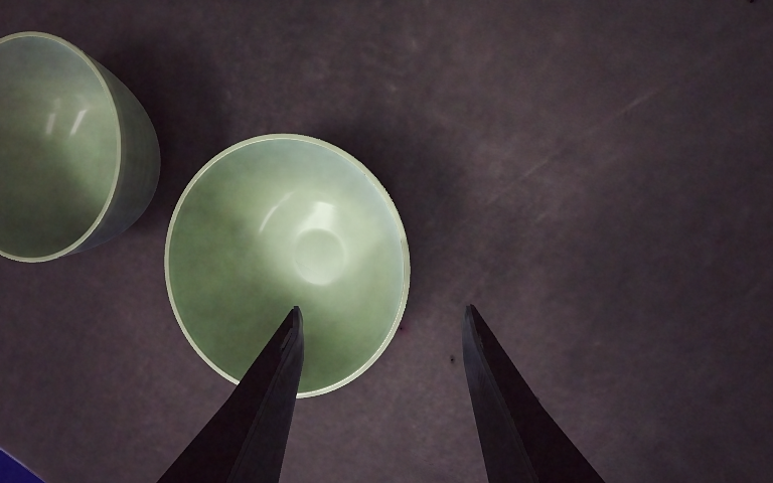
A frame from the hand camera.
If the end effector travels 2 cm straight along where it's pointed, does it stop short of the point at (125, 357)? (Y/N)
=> Y
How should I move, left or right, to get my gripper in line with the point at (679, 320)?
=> right
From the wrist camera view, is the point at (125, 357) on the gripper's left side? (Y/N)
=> Y
